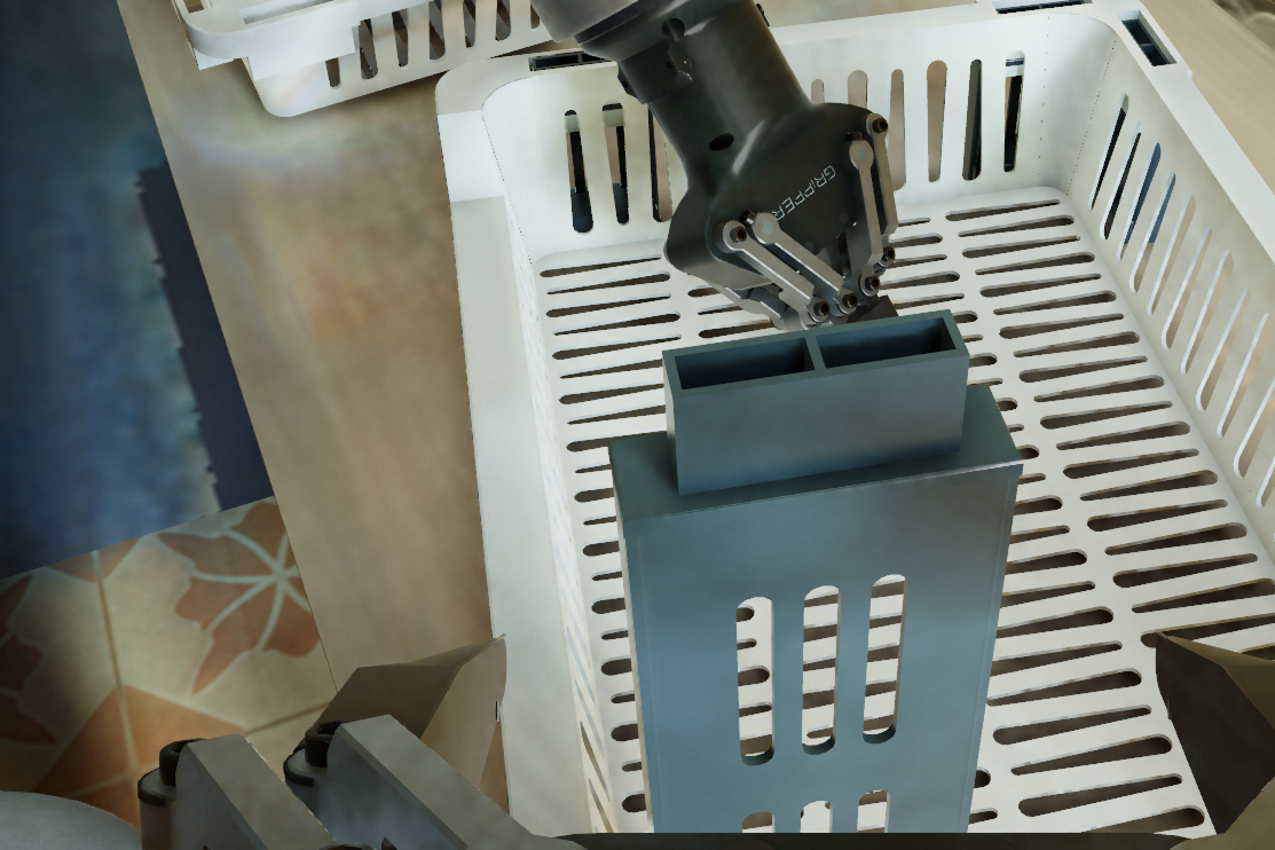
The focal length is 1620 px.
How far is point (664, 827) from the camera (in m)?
0.261
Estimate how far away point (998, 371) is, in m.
0.624
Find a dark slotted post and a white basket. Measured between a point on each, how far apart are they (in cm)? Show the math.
Dark slotted post: at (768, 487), depth ≈ 21.4 cm
White basket: at (1071, 73), depth ≈ 67.8 cm
Offset in the image plane ≈ 18.2 cm
Depth offset = 67.8 − 21.4 = 46.4 cm
Total distance = √(offset in the image plane² + depth offset²) = √(18.2² + 46.4²) = 49.8 cm
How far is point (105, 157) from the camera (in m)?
1.254
